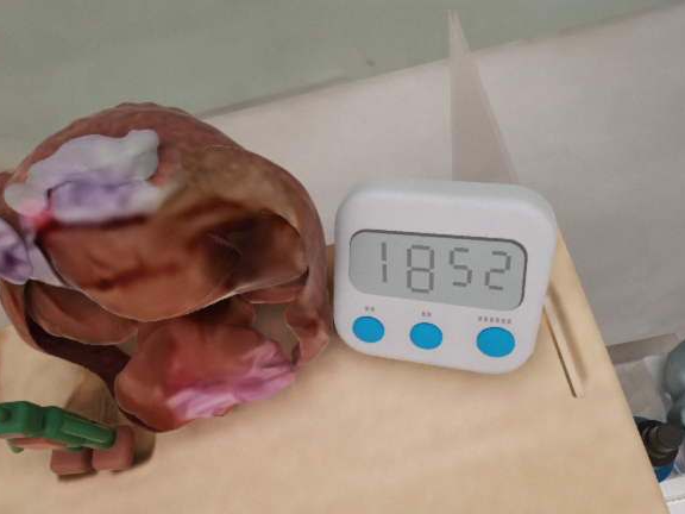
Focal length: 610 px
Between the brown toy at pixel (62, 224) and the white digital timer at pixel (497, 244), the one more in the foreground is the brown toy.
The photo places the spot at (570, 318) at a depth of 7.4 inches.
Relative to the camera, the spot at (163, 67) sits at a depth of 13.1 inches.
Measured point to point, the brown toy at pixel (62, 224) and the spot at (163, 67) are 8.9 inches apart.
